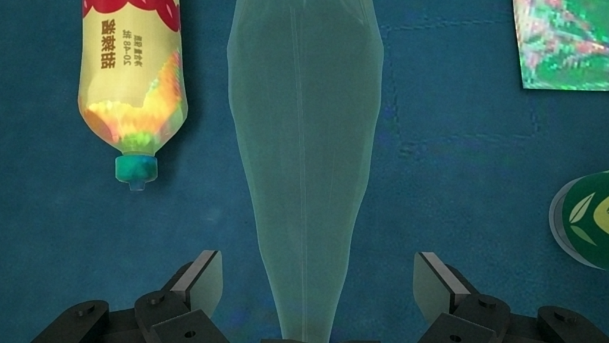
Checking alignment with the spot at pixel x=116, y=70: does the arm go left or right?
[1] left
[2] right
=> [1]
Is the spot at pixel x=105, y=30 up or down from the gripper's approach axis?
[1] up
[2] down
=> [1]
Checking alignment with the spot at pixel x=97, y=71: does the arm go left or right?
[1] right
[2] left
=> [2]
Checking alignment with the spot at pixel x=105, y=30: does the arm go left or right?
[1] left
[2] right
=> [1]
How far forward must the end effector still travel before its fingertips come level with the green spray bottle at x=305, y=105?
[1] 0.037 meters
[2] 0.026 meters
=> [1]
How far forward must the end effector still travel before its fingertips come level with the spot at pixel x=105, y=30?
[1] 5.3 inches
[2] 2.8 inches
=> [2]
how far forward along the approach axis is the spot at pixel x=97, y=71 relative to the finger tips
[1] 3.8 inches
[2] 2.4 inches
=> [2]
